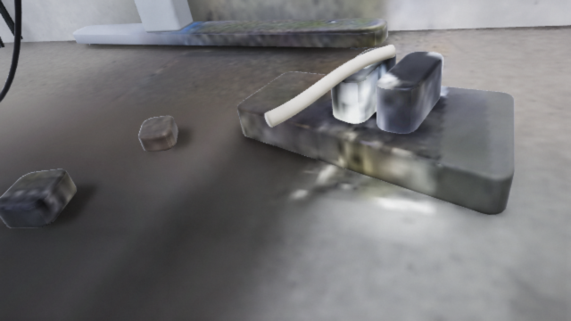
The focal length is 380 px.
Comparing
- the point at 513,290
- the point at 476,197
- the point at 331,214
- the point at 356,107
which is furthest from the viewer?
the point at 356,107

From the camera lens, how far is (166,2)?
2.145 ft

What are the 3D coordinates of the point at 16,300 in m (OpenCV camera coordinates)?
(-0.191, 0.100, 0.273)

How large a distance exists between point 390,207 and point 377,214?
1.2cm

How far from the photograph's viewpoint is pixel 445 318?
0.700ft

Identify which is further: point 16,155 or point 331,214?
point 16,155

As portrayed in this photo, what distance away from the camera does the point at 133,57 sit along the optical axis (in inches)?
28.15

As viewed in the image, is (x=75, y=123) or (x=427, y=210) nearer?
(x=427, y=210)

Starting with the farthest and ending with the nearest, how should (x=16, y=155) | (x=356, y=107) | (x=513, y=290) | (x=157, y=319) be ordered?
(x=16, y=155)
(x=356, y=107)
(x=157, y=319)
(x=513, y=290)

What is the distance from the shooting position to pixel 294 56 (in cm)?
58.7

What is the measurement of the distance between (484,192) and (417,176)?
47 mm

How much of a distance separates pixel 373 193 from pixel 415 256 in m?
0.069

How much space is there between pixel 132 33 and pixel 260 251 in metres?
0.611

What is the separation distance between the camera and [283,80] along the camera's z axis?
430 mm

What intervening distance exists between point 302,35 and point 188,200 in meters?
0.336

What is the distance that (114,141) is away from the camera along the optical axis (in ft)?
1.476

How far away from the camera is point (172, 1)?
0.654m

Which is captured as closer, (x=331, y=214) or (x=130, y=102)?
(x=331, y=214)

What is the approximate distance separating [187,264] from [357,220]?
127 mm

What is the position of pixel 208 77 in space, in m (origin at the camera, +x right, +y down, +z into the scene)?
(-0.115, -0.124, 0.573)

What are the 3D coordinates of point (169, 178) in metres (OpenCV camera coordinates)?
(-0.111, 0.018, 0.368)

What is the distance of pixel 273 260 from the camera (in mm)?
266

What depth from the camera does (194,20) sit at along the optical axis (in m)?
0.731
